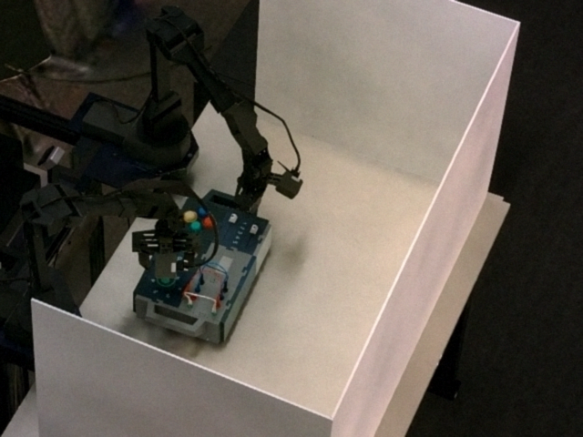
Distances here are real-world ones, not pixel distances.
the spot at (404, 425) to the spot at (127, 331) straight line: 66 cm.
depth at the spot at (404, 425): 426 cm.
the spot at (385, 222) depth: 461 cm.
